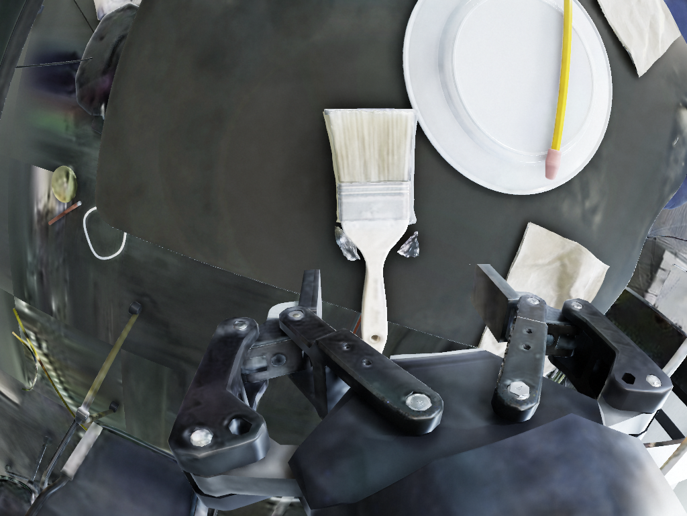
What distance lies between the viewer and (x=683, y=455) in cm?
43.7

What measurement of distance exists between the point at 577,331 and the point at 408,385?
0.271ft

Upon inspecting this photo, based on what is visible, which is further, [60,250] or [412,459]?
[60,250]

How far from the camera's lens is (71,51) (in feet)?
2.383

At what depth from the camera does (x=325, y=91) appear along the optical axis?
0.722ft

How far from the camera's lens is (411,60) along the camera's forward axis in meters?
0.210

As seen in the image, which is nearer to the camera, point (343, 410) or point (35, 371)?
point (343, 410)

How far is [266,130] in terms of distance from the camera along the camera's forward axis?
9.00 inches

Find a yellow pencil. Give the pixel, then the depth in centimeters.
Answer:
[555, 162], 21.7 centimeters

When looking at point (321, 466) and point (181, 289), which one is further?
point (181, 289)

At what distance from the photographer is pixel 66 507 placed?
0.485 metres

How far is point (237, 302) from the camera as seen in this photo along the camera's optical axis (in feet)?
3.501

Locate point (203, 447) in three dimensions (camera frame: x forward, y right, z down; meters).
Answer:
(0.064, -0.031, 0.041)

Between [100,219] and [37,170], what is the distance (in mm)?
339

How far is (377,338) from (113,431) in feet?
3.106

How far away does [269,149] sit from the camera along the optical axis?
0.234 metres

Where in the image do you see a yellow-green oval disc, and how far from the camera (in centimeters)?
(63, 190), 88.5 centimeters

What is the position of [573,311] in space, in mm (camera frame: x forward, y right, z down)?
(111, 87, 20)

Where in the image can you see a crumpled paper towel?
(638, 22)

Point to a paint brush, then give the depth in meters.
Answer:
[363, 157], 0.226 meters

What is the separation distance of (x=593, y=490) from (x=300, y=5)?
0.269 metres
